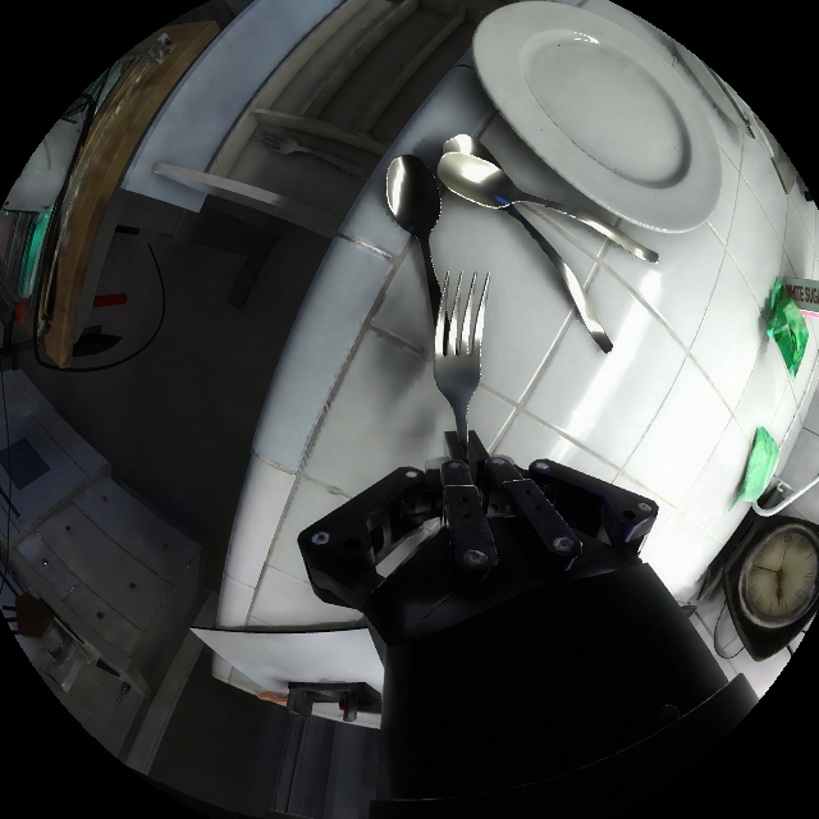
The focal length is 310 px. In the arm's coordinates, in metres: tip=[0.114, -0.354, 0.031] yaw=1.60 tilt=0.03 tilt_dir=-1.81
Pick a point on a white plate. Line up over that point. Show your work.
White plate: pixel (589, 110)
Going straight down, the gripper lands at: (453, 432)
Gap right in the image ≈ 0.096 m
Gap up in the image ≈ 0.226 m
Image right, in the arm's axes = (cos(yaw), sin(yaw)) = (cos(1.60), sin(1.60)) = (-0.029, 1.000)
Image up, in the arm's axes = (-sin(yaw), cos(yaw)) = (-1.000, -0.029)
Move = gap right × image right + gap up × image up = 0.096 × (-0.029, 1.000) + 0.226 × (-1.000, -0.029) = (-0.229, 0.089) m
New position = tip + move = (0.114, -0.354) + (-0.229, 0.089) = (-0.115, -0.265) m
Length of the move = √((-0.229)² + 0.089²) = 0.246 m
Already lined up (within 0.02 m)? 0.246 ≥ 0.02, so no
